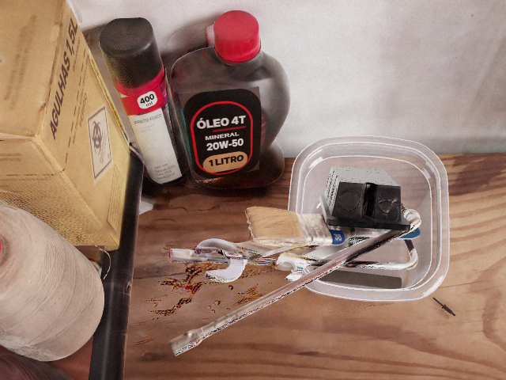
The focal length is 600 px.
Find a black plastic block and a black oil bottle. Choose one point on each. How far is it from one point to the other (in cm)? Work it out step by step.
Black plastic block: pixel (349, 203), depth ≈ 59.0 cm
Black oil bottle: pixel (252, 115), depth ≈ 61.0 cm
Offset across the image ≈ 13.0 cm
Depth offset = 61.0 - 59.0 = 2.0 cm
Distance = √(offset across the image² + depth offset²) = √(13.0² + 2.0²) = 13.2 cm
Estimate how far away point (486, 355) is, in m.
0.650
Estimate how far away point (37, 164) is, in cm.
48.6
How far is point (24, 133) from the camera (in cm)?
43.7
